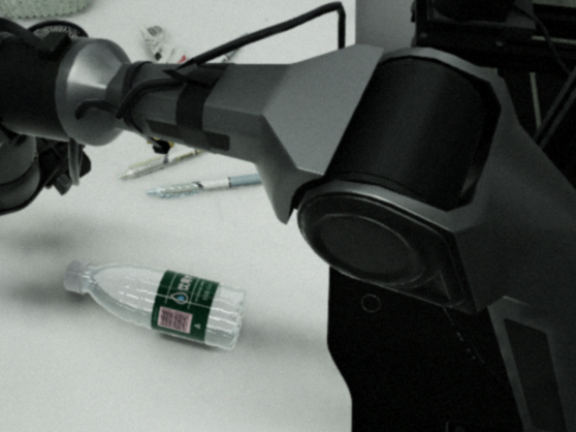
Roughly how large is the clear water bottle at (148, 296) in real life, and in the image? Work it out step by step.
Real size ≈ 16.7 cm
Opposite edges: (75, 278), (240, 320)
Size in the image = √((240 − 75)² + (320 − 278)²) = 170 px
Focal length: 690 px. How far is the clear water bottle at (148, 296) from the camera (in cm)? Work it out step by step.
Depth = focal length × real size / size in the image = 690 × 16.7 / 170 = 67.8 cm
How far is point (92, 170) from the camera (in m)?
0.798
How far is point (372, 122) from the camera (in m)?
0.292
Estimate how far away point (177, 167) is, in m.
0.801
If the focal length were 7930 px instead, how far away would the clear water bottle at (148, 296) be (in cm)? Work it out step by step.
Depth = focal length × real size / size in the image = 7930 × 16.7 / 170 = 779.0 cm
